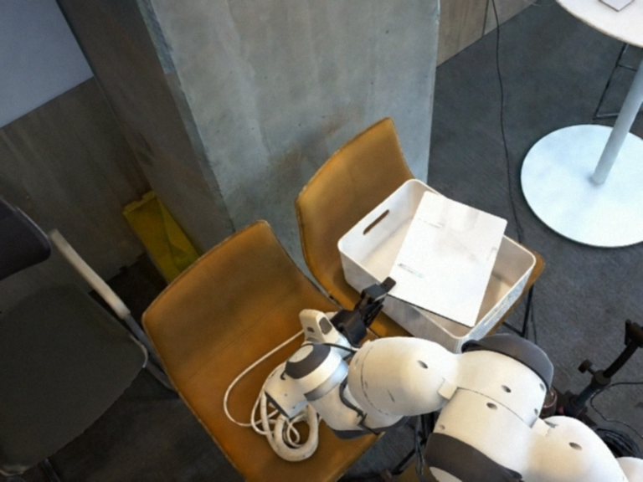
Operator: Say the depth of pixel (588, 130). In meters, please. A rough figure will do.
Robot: 2.8 meters
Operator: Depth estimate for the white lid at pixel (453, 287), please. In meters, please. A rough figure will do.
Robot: 1.4 meters
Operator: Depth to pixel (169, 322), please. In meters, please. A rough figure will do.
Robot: 1.4 meters
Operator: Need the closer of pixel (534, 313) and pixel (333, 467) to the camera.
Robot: Pixel (333, 467)
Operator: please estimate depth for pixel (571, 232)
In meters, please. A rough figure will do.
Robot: 2.5 meters
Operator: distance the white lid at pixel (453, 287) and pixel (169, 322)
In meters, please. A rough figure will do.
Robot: 0.6 meters
